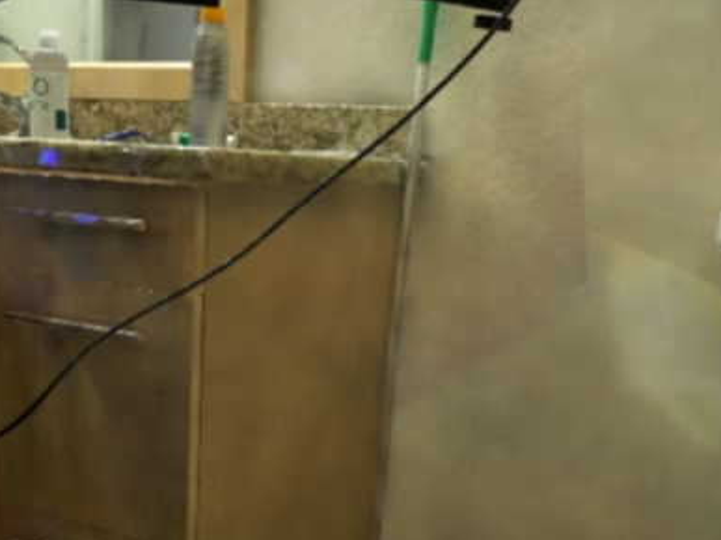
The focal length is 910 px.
Depth estimate for point (177,505), please.
[1] 47.4 centimetres
[2] 215.4 centimetres
[3] 101.1 centimetres
Answer: 3
Determine whether the drawer at (103,235) is located at a distance greater than 50 centimetres from the camera.
[1] Yes
[2] No
Answer: 1
what is distance of point (32,179) to the camera
[1] 156.6 centimetres
[2] 106.5 centimetres
Answer: 2
Which of point (714,155) and point (489,23) is at the greater distance from the camera?
[1] point (489,23)
[2] point (714,155)
Answer: 2
Tell which is farther away: point (280,460) or point (474,213).
[1] point (474,213)
[2] point (280,460)
Answer: 1
depth of point (710,259)
[1] 126.0 centimetres
[2] 607.2 centimetres
[3] 276.6 centimetres
Answer: 1
